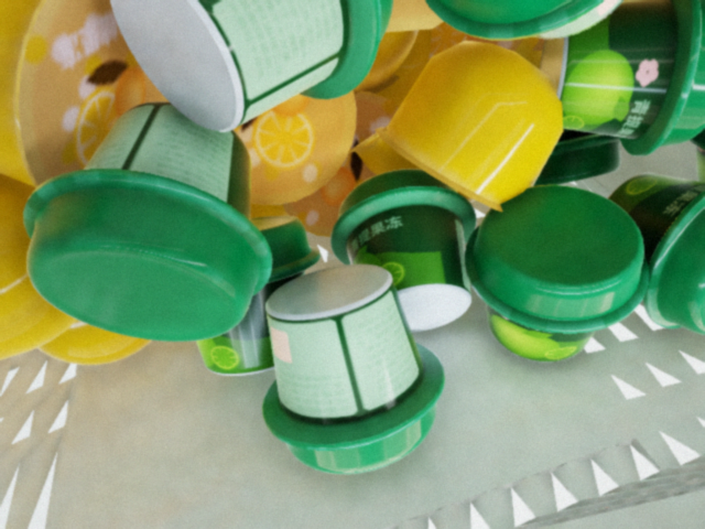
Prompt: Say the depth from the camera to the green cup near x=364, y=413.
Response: 140 mm

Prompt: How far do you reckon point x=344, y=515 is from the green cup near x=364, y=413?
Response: 44 mm

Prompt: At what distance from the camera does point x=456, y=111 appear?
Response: 165 mm

